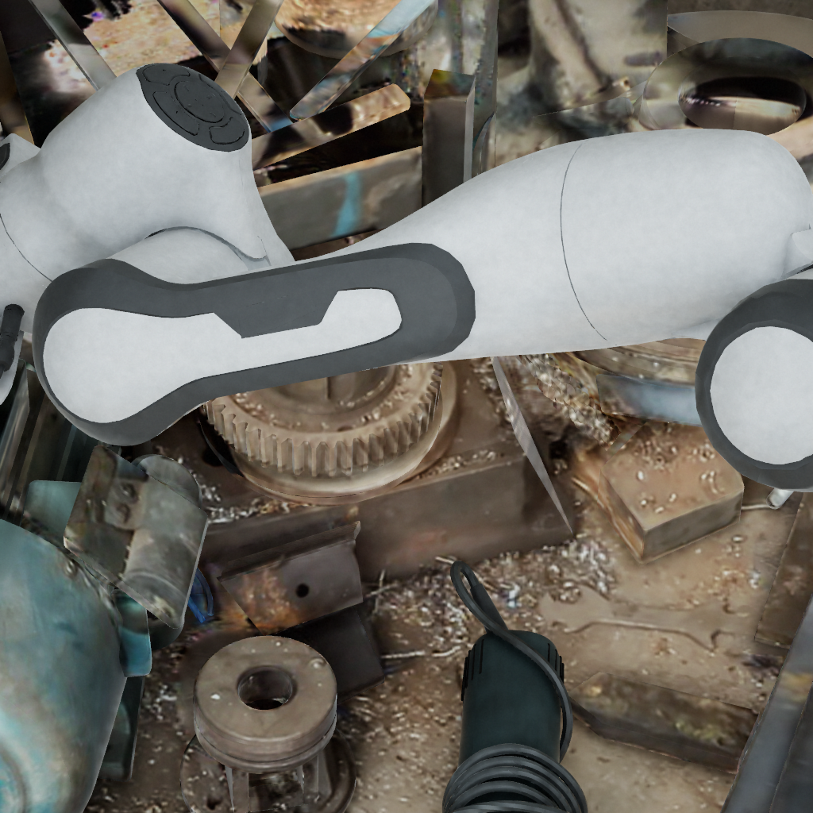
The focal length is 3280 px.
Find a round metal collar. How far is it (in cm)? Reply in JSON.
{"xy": [294, 739], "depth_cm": 199.7}
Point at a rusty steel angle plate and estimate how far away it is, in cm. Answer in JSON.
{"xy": [312, 574], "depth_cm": 213.6}
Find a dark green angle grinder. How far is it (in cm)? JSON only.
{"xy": [529, 756], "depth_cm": 202.2}
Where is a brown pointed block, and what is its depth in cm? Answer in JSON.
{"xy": [611, 708], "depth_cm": 212.5}
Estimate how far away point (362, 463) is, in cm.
210.9
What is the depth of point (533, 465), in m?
2.23
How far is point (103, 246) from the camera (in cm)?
183.3
